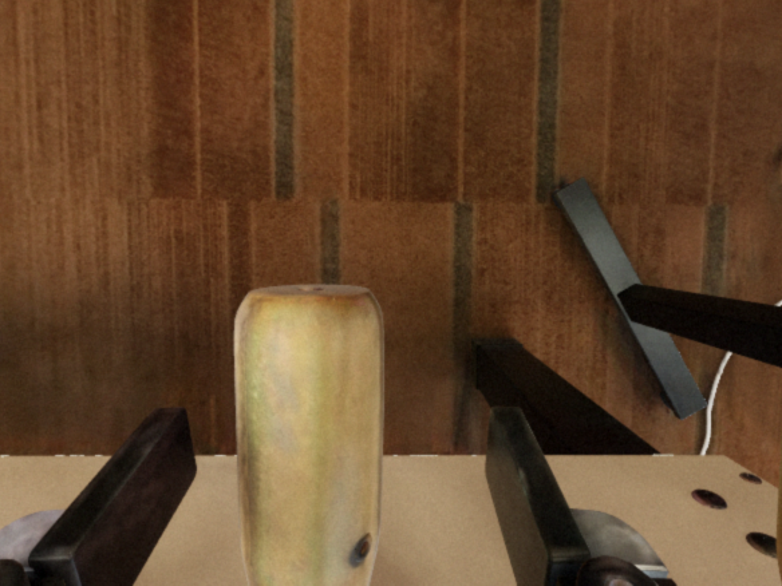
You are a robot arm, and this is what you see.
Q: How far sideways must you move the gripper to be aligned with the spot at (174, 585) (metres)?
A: Left by 0.113 m.
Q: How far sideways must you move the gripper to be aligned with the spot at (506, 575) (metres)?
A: Right by 0.084 m.
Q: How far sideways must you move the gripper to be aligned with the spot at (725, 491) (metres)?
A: Right by 0.287 m.
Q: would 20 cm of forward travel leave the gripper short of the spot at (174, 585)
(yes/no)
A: No.
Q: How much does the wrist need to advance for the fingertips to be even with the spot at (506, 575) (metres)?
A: 0.075 m.
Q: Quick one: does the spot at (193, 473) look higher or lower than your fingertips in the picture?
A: Lower.
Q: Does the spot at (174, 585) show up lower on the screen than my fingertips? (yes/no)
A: Yes.
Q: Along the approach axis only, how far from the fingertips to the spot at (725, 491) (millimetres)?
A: 153 mm.
